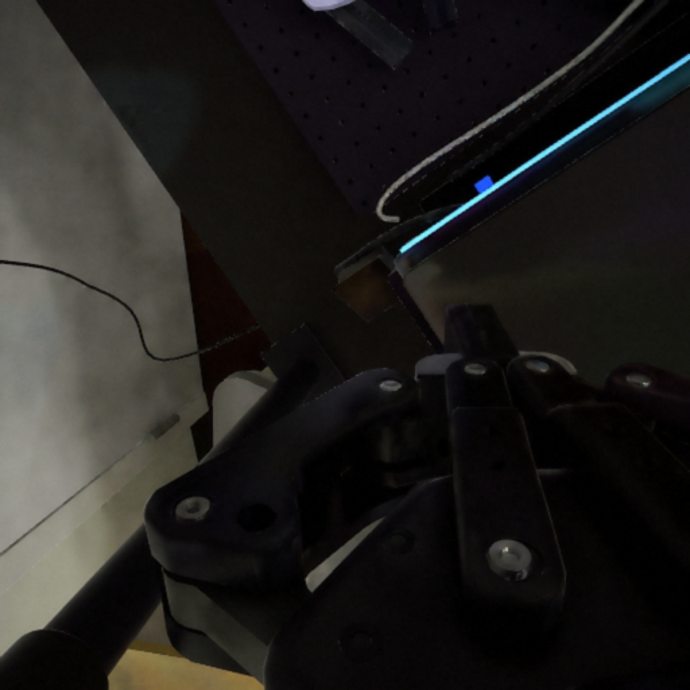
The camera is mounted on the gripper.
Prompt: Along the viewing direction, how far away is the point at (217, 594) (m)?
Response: Approximately 0.083 m.

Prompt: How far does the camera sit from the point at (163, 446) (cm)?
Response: Roughly 134.1 cm from the viewpoint.

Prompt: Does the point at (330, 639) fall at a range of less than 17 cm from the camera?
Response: yes

